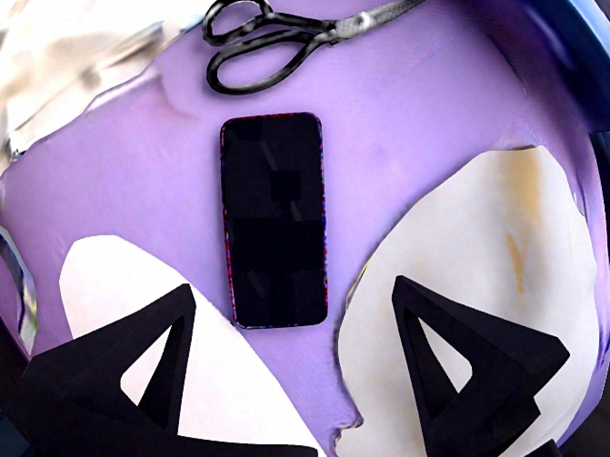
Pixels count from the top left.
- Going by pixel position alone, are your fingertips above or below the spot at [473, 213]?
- below
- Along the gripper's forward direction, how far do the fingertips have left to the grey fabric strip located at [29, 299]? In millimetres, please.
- around 49 millimetres
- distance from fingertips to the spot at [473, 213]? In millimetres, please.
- around 168 millimetres
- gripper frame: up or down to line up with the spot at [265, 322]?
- down
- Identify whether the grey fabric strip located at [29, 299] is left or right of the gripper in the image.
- left
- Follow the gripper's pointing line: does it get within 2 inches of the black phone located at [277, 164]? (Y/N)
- Y
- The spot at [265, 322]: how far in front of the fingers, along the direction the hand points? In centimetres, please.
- around 5.4 centimetres
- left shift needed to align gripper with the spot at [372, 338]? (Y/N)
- N
